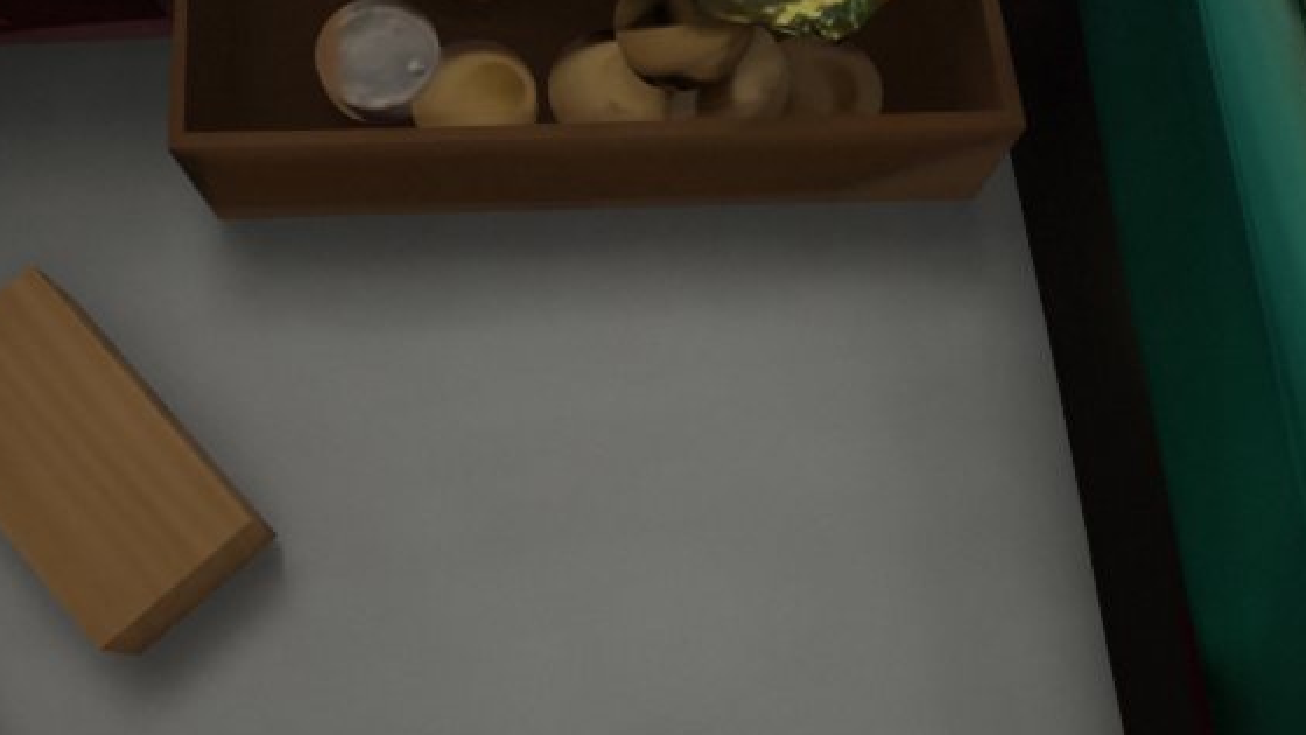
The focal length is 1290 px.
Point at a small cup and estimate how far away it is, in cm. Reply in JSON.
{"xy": [656, 50], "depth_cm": 37.2}
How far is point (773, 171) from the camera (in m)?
0.369
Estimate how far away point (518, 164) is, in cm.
36.1
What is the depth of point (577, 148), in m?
0.352
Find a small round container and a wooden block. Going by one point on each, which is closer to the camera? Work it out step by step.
Small round container: pixel (371, 75), depth ≈ 38.8 cm
Wooden block: pixel (145, 537), depth ≈ 34.4 cm
Comparison: 34.4 < 38.8
Closer: wooden block
